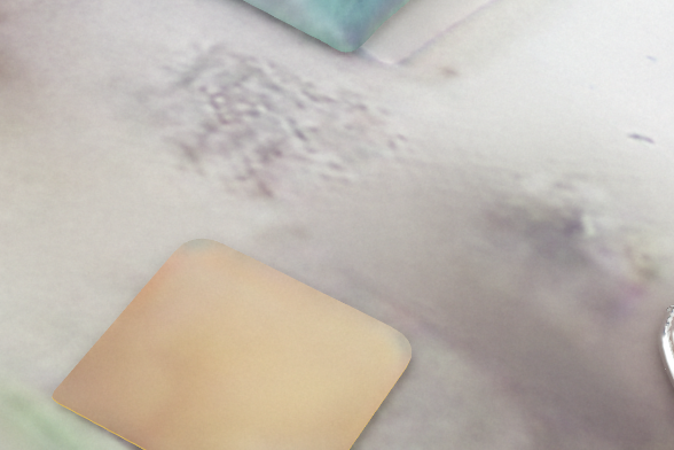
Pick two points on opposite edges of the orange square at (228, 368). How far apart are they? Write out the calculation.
True span ~ 15.4 cm
Edges: (120, 314), (359, 434)
Span in pixels = sqrt((359 - 120)**2 + (434 - 314)**2) = 267 px
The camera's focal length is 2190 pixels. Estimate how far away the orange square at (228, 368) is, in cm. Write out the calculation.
Depth = focal length * true span / span in pixels = 2190 * 15.4 / 267 = 126.3 cm
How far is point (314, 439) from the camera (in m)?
1.201
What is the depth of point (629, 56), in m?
1.484
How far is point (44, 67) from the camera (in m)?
1.413
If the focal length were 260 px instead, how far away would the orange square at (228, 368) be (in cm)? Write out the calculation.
Depth = focal length * true span / span in pixels = 260 * 15.4 / 267 = 15.0 cm
